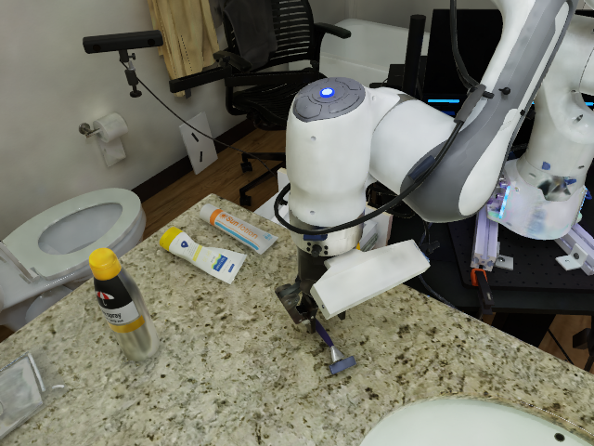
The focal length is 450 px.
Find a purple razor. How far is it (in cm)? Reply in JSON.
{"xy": [350, 363], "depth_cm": 64.3}
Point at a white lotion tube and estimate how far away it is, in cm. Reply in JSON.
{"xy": [232, 261], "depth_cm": 79.0}
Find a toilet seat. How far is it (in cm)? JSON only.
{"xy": [32, 258], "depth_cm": 140.7}
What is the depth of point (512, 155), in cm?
114.8
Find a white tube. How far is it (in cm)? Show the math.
Position in the image: (264, 239)
Opposite edges: (210, 217), (270, 246)
Span in the image = sqrt((270 - 210)^2 + (246 - 217)^2) = 67 px
True span ≈ 13.0 cm
Depth = focal length * true span / span in the image = 450 * 13.0 / 67 = 87.3 cm
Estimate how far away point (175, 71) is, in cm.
204.9
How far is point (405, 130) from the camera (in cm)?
44.7
